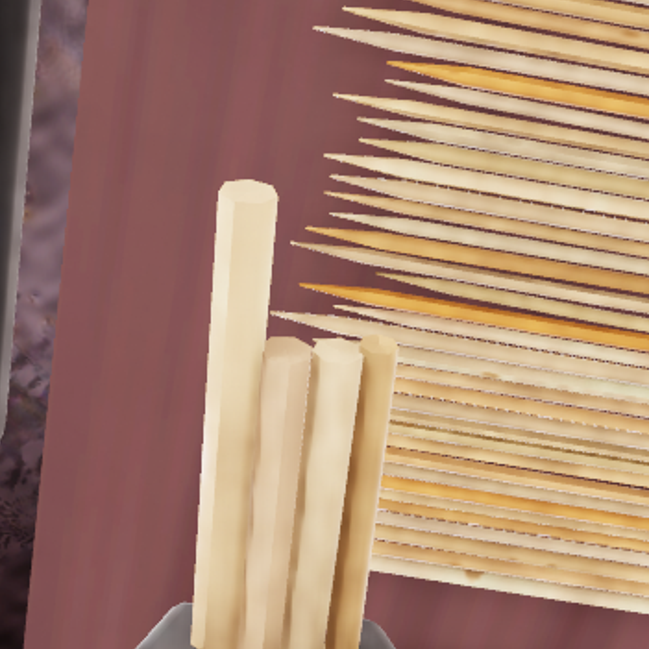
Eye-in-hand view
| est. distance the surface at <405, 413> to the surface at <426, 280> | 0.034 metres. |
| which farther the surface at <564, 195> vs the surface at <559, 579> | The surface at <559, 579>. |
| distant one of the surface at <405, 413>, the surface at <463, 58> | The surface at <405, 413>. |
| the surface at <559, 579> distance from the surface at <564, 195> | 0.102 metres. |
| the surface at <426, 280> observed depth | 0.269 metres. |
